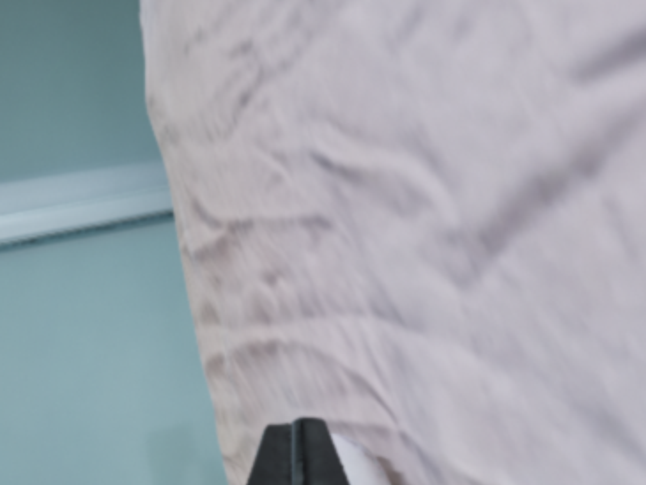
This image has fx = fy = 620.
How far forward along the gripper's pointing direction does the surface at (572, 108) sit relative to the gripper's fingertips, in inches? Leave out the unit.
1.5
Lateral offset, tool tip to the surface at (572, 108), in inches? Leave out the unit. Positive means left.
-1.9
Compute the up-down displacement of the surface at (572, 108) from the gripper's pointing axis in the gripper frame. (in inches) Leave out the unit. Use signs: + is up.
+1.6
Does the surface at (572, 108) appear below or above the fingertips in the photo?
above
